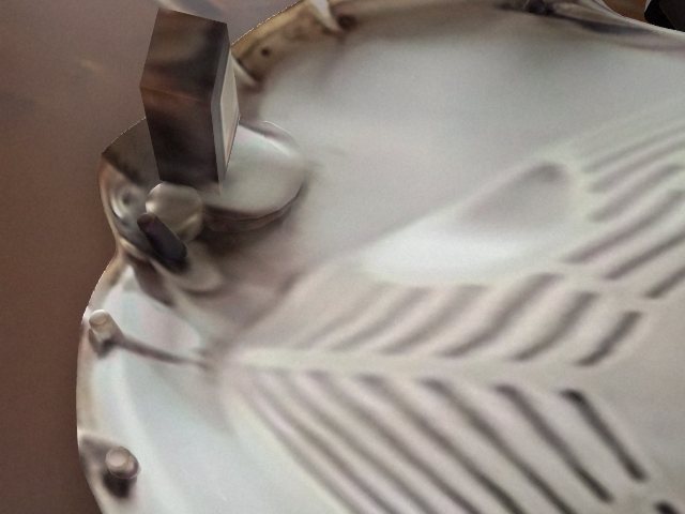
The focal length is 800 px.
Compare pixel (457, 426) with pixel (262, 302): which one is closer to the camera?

pixel (457, 426)

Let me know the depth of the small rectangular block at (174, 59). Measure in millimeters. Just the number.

192

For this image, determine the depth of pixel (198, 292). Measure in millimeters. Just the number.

209

